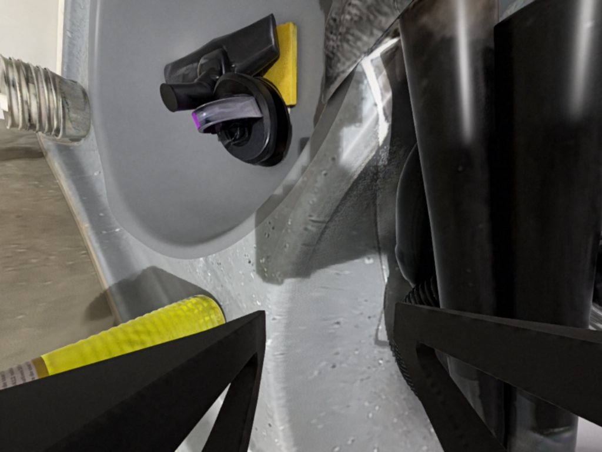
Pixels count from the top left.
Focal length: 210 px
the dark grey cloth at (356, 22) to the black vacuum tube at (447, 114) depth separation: 0.026 m
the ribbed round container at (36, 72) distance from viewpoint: 0.324 m
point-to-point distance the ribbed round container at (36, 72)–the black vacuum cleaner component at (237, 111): 0.330 m
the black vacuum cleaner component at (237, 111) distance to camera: 0.300 m
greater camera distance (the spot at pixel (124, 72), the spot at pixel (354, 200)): the spot at pixel (124, 72)
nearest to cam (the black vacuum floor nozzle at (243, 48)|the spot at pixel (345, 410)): the spot at pixel (345, 410)
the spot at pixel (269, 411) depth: 0.193 m
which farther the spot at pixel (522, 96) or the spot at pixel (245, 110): the spot at pixel (245, 110)
